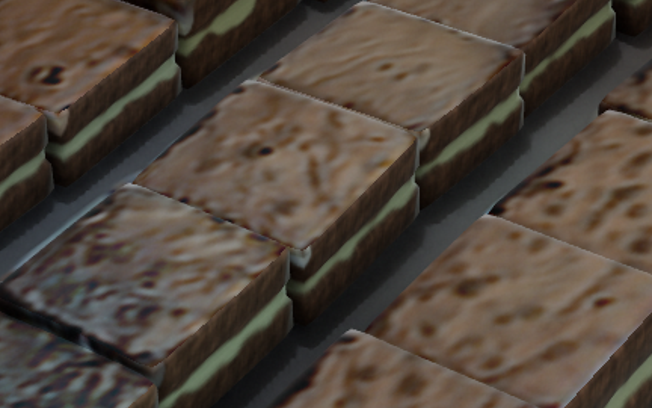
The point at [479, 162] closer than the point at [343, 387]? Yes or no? No
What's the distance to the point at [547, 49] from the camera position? 71.6 centimetres
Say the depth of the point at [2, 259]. 67.3 centimetres
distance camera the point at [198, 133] 67.2 centimetres
